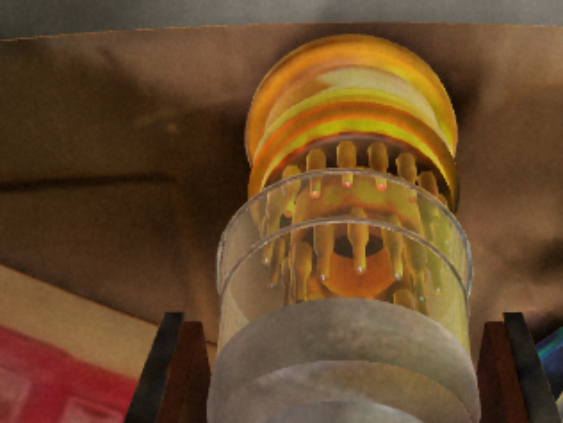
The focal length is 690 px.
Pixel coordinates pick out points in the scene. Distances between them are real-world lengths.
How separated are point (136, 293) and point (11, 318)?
4.3cm

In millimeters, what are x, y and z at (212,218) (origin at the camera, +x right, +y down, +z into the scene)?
(-21, 2, 209)

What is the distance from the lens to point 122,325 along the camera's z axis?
8.90 inches

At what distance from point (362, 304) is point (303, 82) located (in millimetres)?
81

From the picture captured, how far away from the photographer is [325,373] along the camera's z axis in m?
0.09

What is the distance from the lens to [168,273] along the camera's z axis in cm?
22.3

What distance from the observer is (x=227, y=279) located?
124 millimetres

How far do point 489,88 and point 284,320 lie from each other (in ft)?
0.36

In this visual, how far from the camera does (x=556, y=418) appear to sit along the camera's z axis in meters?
0.09

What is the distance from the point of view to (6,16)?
174 mm

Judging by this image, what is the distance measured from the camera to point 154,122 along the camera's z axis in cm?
19.2

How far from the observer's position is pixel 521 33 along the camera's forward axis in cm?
17.1

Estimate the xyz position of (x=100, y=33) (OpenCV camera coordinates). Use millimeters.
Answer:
(-49, -47, 178)

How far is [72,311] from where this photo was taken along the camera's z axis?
0.726 feet

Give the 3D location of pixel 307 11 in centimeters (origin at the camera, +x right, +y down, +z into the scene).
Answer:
(0.6, -5.0, 16.9)
